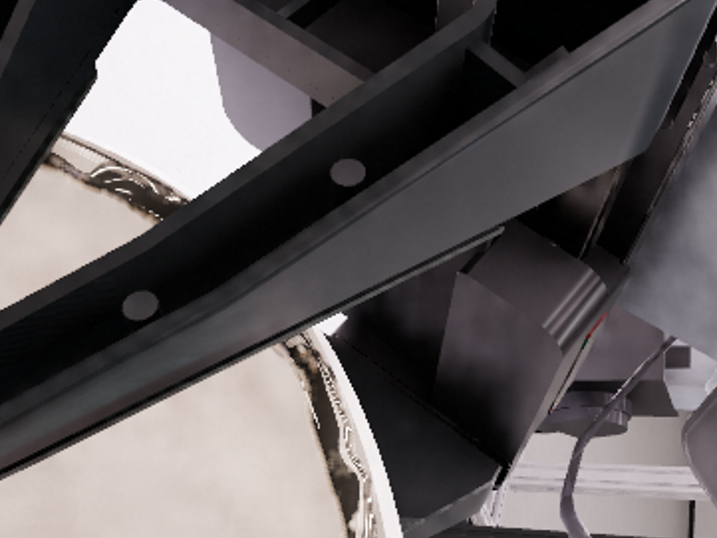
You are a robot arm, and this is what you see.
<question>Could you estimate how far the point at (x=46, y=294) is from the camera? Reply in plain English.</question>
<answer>From the look of it, the point at (x=46, y=294) is 6.6cm from the camera.</answer>
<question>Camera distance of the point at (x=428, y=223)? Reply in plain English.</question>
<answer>Along the camera's viewing axis, the point at (x=428, y=223) is 7.0cm out.</answer>
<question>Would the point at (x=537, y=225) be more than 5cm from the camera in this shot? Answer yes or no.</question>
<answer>yes</answer>
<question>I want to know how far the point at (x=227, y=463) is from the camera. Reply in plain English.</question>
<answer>The point at (x=227, y=463) appears at a camera distance of 13.8cm.</answer>
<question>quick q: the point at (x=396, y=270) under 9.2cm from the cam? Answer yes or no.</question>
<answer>yes</answer>
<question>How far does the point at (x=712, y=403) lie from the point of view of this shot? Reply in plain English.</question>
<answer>In this image, the depth of the point at (x=712, y=403) is roughly 11.3cm.</answer>
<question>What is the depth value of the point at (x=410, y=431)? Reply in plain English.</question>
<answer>In this image, the depth of the point at (x=410, y=431) is roughly 16.9cm.</answer>
